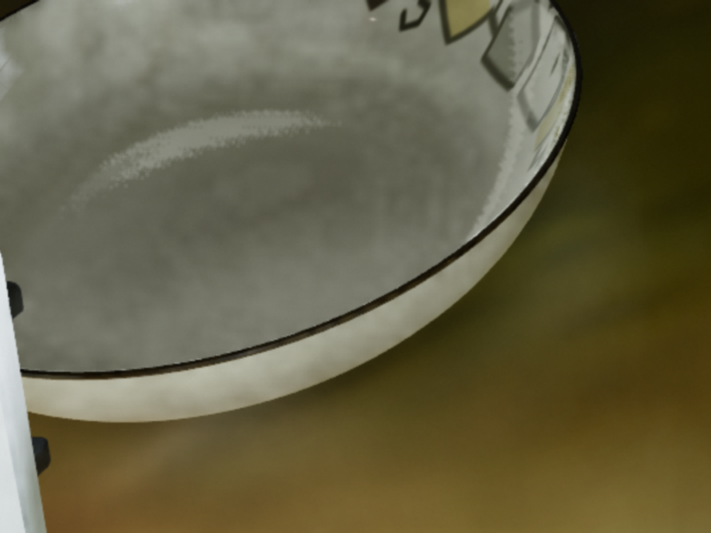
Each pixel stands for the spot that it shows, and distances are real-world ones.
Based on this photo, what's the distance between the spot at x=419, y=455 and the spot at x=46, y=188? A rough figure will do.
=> 7 in.
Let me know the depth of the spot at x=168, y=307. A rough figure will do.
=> 28 in.
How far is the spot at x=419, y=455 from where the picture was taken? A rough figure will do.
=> 26 in.
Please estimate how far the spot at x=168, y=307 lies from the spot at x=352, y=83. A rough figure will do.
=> 4 in.
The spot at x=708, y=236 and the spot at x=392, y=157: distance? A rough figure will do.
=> 4 in.
